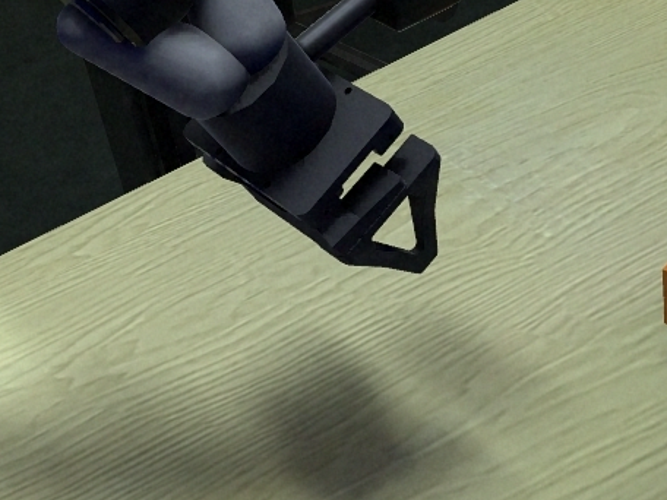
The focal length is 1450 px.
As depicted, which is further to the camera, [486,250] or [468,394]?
[486,250]

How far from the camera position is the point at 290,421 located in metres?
0.810

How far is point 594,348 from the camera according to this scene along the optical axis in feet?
2.684

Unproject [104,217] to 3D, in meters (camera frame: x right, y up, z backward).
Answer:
(-0.157, 0.023, -0.991)

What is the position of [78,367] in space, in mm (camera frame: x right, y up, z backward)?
(-154, -71, -874)

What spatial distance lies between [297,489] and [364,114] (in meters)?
0.225

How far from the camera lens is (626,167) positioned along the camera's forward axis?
94.3 cm

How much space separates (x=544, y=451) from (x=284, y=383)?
0.158m

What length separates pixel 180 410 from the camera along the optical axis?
83.1 cm

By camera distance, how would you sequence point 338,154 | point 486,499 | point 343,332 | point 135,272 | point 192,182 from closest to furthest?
point 338,154 → point 486,499 → point 343,332 → point 135,272 → point 192,182

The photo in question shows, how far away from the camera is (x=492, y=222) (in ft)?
3.018

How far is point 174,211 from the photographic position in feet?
3.227

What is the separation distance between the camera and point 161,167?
4.225 ft

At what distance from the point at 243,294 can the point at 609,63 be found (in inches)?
13.01

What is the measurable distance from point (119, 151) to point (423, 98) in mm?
406

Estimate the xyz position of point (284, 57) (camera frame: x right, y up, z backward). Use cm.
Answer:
(-2.1, 8.4, -62.8)

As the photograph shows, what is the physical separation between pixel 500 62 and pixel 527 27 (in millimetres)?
51

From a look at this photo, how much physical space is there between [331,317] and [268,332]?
0.127ft

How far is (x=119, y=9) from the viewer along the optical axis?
59.5 centimetres

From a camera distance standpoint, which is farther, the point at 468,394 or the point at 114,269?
the point at 114,269

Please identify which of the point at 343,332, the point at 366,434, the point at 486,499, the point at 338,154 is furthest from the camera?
the point at 343,332

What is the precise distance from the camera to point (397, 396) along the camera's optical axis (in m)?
0.813
